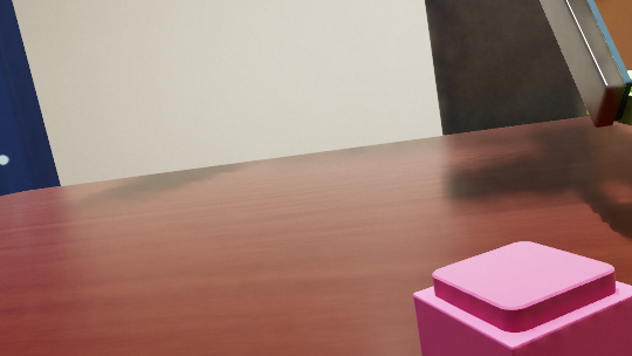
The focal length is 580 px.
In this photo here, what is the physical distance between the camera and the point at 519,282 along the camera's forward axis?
10.5 cm

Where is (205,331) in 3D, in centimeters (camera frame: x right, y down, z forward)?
(-3.2, 4.5, 17.0)

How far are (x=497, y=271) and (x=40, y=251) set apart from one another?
0.893ft

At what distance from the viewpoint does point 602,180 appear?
10.02 inches

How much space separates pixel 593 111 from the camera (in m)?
0.179

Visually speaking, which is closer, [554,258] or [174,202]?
[554,258]

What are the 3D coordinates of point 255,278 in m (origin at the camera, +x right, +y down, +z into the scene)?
(-0.021, 0.036, 0.209)

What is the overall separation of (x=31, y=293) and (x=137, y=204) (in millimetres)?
169

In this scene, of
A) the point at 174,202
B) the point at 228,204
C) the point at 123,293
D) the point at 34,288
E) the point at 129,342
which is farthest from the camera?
the point at 174,202

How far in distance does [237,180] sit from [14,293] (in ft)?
0.672

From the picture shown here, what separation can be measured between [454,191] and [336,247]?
86 mm

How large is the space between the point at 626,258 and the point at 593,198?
2.76 inches

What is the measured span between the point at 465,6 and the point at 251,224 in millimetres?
342

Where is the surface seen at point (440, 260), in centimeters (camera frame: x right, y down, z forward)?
(4.2, 2.8, 19.2)

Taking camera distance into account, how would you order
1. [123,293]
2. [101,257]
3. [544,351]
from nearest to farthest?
[544,351] < [123,293] < [101,257]

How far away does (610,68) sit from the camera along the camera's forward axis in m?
0.169

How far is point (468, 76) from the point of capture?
0.538 meters

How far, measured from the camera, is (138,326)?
0.184 meters

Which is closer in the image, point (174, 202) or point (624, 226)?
point (624, 226)

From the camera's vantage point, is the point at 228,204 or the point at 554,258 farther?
the point at 228,204

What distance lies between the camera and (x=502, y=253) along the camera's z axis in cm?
12.2

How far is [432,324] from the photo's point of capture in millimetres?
116

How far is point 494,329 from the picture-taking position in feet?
0.325
